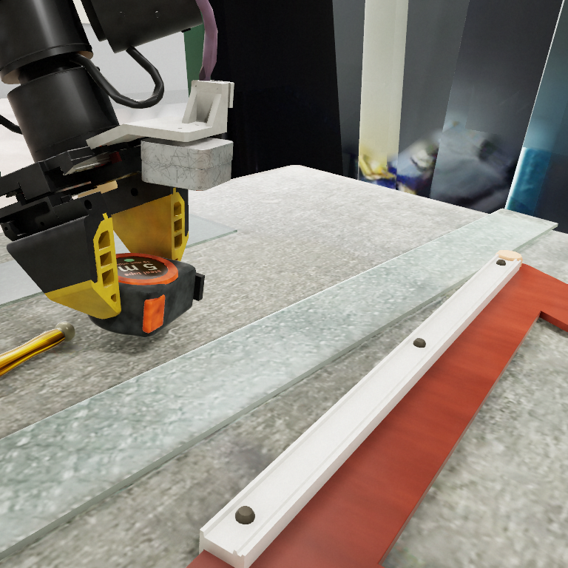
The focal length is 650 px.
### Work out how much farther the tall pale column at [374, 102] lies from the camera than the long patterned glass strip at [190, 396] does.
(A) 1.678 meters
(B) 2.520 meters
(A)

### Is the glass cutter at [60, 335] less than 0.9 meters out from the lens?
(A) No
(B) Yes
(B)

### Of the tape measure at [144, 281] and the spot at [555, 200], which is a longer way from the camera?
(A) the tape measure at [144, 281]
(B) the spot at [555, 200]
(B)

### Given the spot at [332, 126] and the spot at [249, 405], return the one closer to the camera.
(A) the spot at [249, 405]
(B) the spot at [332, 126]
(A)

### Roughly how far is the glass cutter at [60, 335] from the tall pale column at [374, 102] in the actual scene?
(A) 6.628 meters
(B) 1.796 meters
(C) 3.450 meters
(B)

